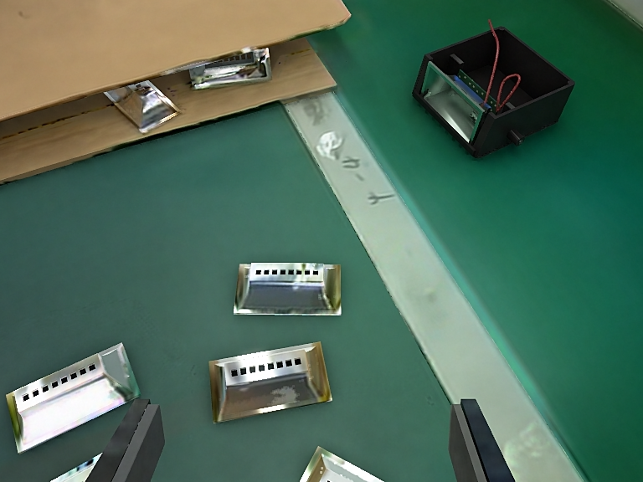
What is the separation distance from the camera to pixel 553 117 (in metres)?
0.406

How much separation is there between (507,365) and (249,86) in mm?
283

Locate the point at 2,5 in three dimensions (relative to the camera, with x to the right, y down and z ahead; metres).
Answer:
(-0.254, -0.188, 0.436)

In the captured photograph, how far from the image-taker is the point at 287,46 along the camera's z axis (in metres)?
0.461

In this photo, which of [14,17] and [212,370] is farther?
[14,17]

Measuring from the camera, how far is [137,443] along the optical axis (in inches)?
5.36

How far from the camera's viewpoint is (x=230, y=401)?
0.282 m

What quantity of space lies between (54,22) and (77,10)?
2.1 cm

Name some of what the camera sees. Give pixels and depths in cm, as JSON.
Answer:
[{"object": "pale grey strip", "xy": [470, 361], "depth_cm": 30.3}]

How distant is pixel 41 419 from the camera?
276mm

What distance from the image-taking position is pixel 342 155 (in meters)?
0.395

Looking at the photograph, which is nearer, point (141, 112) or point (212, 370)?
point (212, 370)

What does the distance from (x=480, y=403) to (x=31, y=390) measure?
23.2 cm

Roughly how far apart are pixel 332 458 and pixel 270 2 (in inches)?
13.64

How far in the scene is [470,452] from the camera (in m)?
0.131

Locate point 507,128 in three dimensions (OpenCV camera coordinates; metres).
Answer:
(0.132, -0.080, 0.382)

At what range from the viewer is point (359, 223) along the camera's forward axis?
1.179ft

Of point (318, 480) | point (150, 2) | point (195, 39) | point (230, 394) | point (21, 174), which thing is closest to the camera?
point (318, 480)
